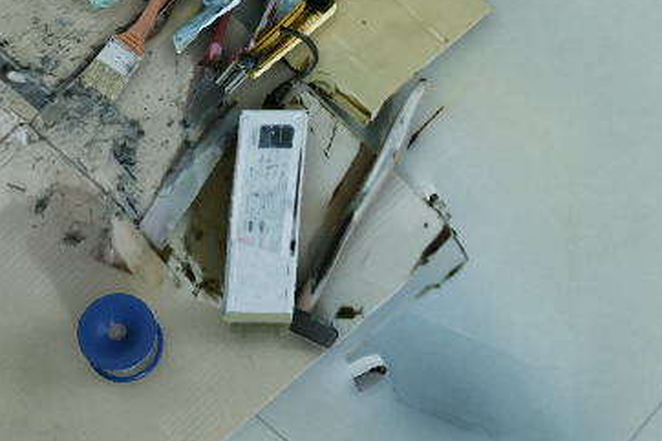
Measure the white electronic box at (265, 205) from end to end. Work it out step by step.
Physical size ≈ 24.0 cm
Edge pixels: (255, 332), (274, 95)
Size in pixels = √((274 - 255)² + (332 - 95)²) = 238 px
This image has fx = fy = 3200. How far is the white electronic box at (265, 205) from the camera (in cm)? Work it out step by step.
Distance = focal length × physical size / size in pixels = 3200 × 24.0 / 238 = 322.7 cm
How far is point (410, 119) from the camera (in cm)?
320.2
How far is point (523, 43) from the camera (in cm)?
326.6
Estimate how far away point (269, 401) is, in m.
3.138
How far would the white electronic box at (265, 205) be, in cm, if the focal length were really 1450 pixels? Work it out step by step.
Distance = focal length × physical size / size in pixels = 1450 × 24.0 / 238 = 146.2 cm
